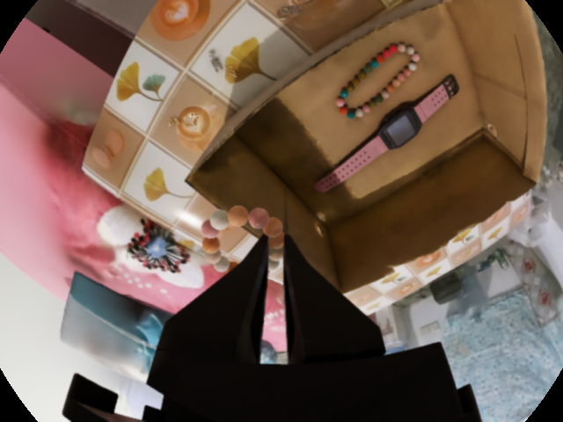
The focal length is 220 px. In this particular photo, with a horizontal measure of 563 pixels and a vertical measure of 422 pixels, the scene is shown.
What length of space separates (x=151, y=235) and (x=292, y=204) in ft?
0.799

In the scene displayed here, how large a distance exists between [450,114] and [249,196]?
0.897ft

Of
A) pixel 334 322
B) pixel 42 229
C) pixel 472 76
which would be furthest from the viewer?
pixel 42 229

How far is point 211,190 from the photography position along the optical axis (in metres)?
0.166

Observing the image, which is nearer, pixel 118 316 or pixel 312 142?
pixel 312 142

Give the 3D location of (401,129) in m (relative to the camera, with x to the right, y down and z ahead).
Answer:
(0.139, -0.094, 0.219)

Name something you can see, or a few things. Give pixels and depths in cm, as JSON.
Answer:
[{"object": "orange pink bead bracelet", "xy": [263, 221], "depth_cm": 10.2}, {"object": "multicolour bead bracelet", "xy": [339, 100], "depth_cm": 20.8}, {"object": "pink strap watch", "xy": [411, 120], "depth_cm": 21.0}]

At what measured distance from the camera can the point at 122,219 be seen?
0.305 m

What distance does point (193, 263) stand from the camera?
377 millimetres

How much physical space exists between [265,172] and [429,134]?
0.221 m

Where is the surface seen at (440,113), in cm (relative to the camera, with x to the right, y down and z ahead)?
(20.1, -12.3, 21.2)

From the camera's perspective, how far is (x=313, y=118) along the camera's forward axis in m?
0.231

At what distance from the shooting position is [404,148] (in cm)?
25.0

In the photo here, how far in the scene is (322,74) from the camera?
0.197 meters

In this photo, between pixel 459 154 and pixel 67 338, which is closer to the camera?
pixel 459 154

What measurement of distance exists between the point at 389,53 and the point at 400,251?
22.6 centimetres

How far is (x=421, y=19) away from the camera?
0.456 ft

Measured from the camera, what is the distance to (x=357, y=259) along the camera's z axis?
0.277 metres
